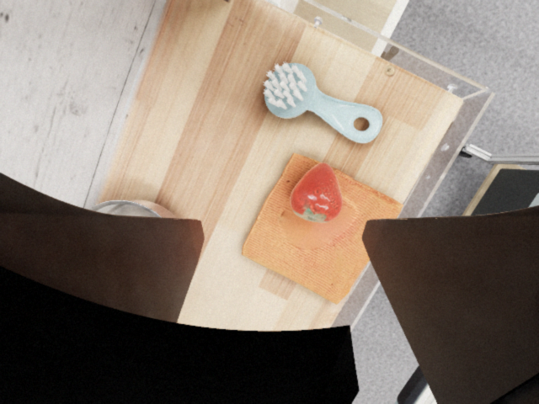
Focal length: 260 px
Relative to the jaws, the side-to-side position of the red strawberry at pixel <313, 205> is 2.5 cm right.
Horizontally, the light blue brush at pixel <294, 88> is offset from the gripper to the right.
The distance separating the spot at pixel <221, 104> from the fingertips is 14.7 cm.
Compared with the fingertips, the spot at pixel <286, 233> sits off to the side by 0.9 cm right.
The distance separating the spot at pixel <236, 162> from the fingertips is 12.4 cm.
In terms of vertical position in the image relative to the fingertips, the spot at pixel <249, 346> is further down.
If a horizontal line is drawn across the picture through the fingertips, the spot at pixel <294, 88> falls above it.
